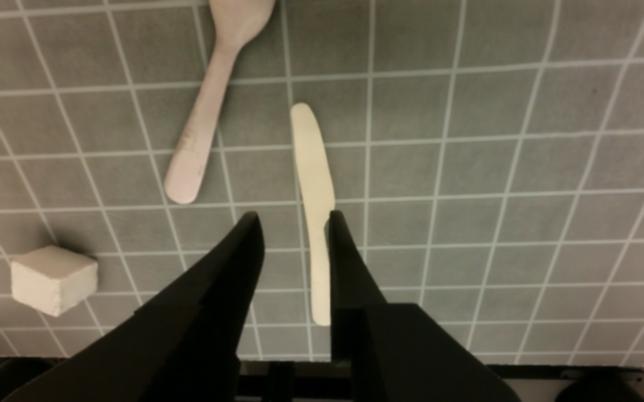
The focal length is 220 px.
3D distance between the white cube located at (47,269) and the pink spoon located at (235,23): 203 mm
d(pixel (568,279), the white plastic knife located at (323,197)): 204 mm
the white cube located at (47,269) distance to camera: 154 mm
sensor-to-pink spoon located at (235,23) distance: 116 mm
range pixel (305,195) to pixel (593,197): 196 mm
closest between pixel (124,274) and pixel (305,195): pixel (305,195)
